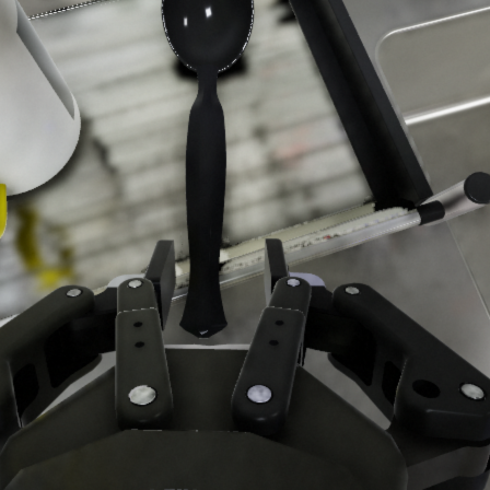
The forward distance from the fingertips along the approach axis to the black spoon @ (196, 26) is 12.7 centimetres.
Along where the gripper points, the separation between its tips and point (184, 74) is 11.7 centimetres.
In the left-right direction, the black spoon @ (196, 26) is displaced from the claw by 1.7 centimetres left.
To aim the arm at point (184, 74), jog it 2.5 centimetres left and 7.0 centimetres up.
